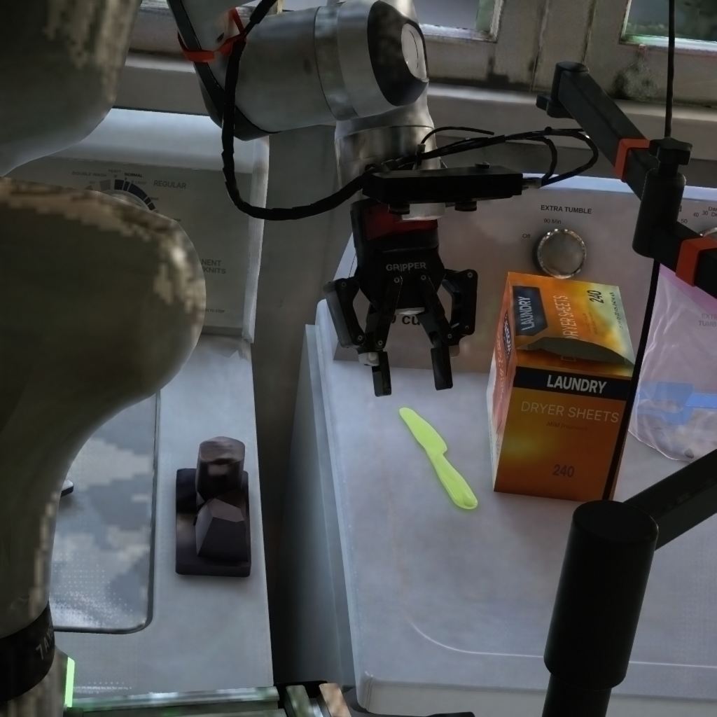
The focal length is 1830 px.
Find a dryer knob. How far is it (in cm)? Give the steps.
Position in the image: (552, 257)
Edge pixels: (532, 254), (586, 254)
Size in pixels = 586 − 532 = 54 px
Physical size ≈ 5.1 cm
Depth = focal length × physical size ÷ size in pixels = 1830 × 5.1 ÷ 54 = 172.8 cm
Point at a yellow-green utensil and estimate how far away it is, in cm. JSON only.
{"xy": [430, 437], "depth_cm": 162.3}
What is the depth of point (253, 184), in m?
1.73
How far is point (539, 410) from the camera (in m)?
1.52
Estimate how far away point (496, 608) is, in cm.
139.9
